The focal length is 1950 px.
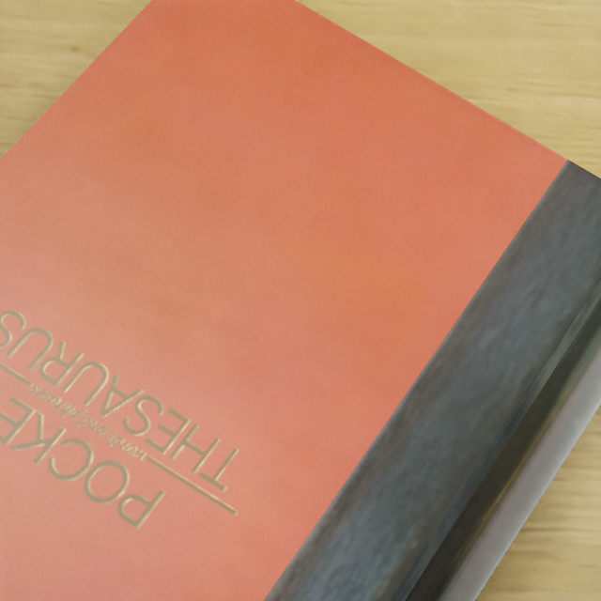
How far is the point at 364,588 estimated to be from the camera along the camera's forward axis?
45.8cm

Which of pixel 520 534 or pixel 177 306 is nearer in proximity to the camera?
pixel 177 306

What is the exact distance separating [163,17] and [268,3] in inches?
1.23

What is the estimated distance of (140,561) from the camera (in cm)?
45.2

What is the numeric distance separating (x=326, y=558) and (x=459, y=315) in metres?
0.082

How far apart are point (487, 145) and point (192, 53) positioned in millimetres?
86

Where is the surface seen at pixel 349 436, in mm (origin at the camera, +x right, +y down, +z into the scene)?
(12, 33, 482)

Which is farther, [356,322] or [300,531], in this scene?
[356,322]

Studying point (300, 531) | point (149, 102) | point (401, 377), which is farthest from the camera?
point (149, 102)

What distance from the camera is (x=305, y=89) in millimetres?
543

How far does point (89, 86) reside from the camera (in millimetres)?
530

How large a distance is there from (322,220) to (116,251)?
56mm

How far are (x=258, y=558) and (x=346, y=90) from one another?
0.491ft

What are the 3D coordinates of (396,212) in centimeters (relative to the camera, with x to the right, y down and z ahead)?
(2.6, -2.4, 52.4)

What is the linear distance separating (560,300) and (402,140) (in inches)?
2.52

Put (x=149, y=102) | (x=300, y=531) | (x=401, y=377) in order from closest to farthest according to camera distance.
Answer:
(x=300, y=531), (x=401, y=377), (x=149, y=102)

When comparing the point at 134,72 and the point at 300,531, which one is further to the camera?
the point at 134,72

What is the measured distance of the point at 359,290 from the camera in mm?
507

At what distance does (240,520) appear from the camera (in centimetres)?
46.3

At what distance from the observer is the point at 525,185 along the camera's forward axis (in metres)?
0.538

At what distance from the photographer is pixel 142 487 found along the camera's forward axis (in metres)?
0.463

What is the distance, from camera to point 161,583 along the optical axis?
1.476 feet

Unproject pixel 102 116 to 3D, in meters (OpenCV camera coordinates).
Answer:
(-0.053, -0.049, 0.525)
